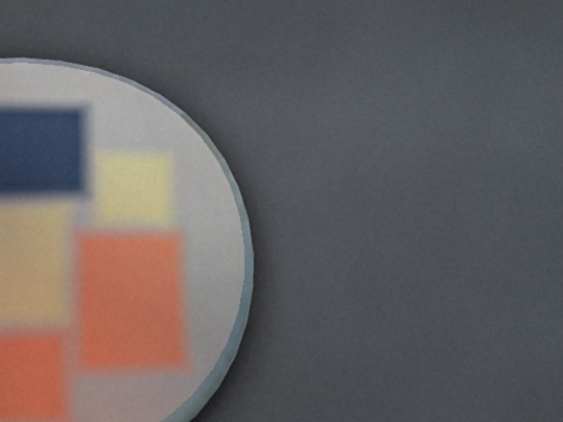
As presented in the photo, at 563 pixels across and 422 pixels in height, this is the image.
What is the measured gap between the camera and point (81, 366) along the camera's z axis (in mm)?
485

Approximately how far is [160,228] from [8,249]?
0.02 meters

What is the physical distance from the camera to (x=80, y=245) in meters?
0.49

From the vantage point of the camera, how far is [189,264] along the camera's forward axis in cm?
49.6

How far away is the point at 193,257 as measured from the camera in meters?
0.50

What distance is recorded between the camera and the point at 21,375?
0.48m

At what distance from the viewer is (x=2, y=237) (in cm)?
49.4

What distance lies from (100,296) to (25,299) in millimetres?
10

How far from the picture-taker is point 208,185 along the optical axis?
50.4 cm

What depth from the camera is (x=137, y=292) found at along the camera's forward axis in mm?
492

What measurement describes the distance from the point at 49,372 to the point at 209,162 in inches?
1.62

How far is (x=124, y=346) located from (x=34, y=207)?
2.4 cm

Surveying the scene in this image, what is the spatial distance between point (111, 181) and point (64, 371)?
31mm

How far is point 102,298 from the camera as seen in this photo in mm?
491

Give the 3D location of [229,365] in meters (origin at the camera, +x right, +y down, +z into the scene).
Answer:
(-0.007, 0.020, 0.490)

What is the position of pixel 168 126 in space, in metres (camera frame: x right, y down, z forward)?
(-0.015, -0.012, 0.508)

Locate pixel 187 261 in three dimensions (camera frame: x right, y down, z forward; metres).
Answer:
(-0.013, 0.007, 0.496)
